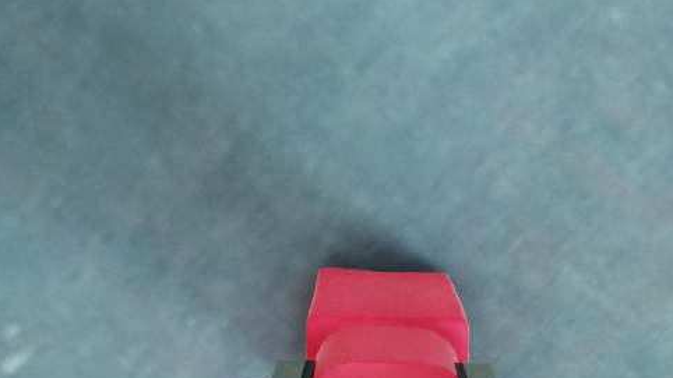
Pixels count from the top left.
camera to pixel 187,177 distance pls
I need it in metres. Around 0.196 m.
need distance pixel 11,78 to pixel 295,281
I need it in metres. Around 0.081 m.
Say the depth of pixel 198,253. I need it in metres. 0.199 m from the camera.
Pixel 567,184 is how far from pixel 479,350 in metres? They're about 0.046 m apart.
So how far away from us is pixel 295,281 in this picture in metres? Roughly 0.199 m from the viewpoint.
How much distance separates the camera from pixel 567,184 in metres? It's roughly 0.192 m from the lens.
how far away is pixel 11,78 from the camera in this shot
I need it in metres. It's 0.195 m away.
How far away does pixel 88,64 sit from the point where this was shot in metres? That's 0.193 m.
